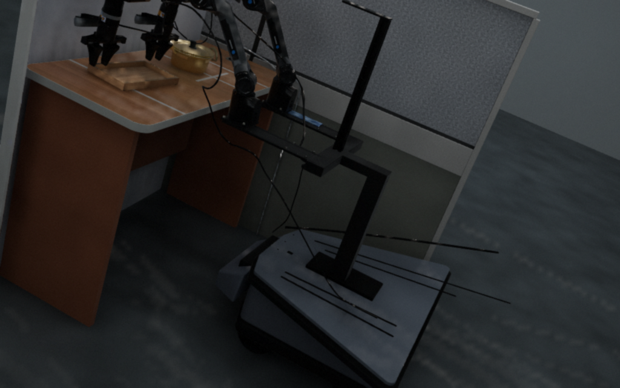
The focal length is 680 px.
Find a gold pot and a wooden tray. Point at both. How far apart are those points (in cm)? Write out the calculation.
Gold pot: at (180, 62), depth ≈ 243.5 cm
Wooden tray: at (128, 73), depth ≈ 220.8 cm
Gap in the image plane ≈ 14.8 cm
Depth gap = 243.5 − 220.8 = 22.7 cm
Total distance = √(gap in the image plane² + depth gap²) = √(14.8² + 22.7²) = 27.1 cm
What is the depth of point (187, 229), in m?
2.95
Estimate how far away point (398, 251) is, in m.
2.92
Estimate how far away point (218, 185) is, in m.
3.07
